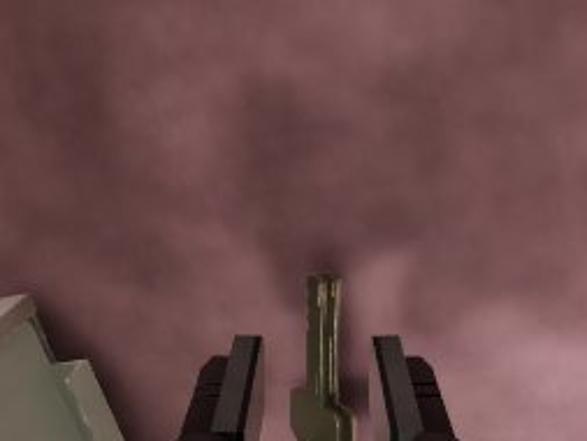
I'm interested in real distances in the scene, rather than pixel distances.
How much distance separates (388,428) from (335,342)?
0.169 ft

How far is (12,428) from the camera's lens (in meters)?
0.191

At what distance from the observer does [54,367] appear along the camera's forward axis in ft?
0.683

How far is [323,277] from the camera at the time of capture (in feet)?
0.575

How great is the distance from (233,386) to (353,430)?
5.8 cm

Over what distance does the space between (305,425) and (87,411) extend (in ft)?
0.221

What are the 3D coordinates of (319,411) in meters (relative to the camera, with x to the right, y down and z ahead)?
(0.008, 0.055, 0.186)

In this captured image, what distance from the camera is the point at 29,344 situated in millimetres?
203

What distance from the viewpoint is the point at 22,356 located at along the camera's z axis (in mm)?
199

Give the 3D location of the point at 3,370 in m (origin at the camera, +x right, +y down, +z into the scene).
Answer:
(-0.084, 0.044, 0.192)

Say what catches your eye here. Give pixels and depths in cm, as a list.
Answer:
- keys [312, 423]: 19.0 cm

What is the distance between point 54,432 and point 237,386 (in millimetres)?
97

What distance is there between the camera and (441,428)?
0.132 meters

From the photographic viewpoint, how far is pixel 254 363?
0.483 feet

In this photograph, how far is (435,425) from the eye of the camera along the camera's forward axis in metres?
0.132
